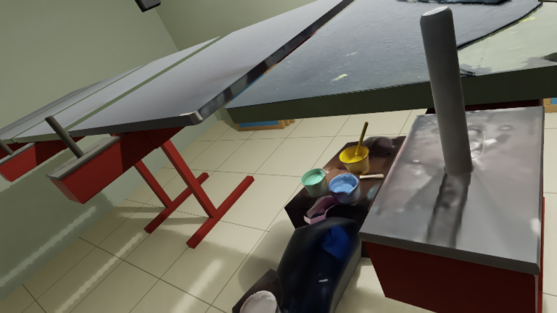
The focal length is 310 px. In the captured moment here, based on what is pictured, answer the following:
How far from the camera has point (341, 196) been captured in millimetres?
1035

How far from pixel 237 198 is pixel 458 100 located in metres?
1.75

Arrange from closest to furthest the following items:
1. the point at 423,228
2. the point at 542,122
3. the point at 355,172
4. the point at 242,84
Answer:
the point at 423,228, the point at 542,122, the point at 242,84, the point at 355,172

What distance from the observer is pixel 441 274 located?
11.5 centimetres

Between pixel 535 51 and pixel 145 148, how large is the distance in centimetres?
45.2

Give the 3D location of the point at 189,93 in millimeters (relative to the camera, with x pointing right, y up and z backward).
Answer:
(-118, 84, -418)

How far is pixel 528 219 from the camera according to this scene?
0.10 meters

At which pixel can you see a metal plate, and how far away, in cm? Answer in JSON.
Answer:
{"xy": [458, 208], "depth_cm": 11.5}

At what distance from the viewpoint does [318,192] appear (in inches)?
44.58

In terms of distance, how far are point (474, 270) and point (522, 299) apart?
0.052ft

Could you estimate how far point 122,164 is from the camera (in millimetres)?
443

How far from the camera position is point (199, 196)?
1.62 meters

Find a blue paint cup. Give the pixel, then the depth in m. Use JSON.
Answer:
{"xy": [347, 181], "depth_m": 1.100}

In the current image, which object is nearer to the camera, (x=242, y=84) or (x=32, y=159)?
(x=242, y=84)

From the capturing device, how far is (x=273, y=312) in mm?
933

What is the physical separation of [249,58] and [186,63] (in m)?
0.32

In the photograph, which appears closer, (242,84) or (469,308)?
(469,308)

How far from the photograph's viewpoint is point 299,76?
27.6 centimetres

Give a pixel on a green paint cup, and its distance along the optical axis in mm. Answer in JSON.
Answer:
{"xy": [312, 176], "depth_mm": 1187}

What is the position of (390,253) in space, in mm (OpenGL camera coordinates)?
(44, -38, -123)
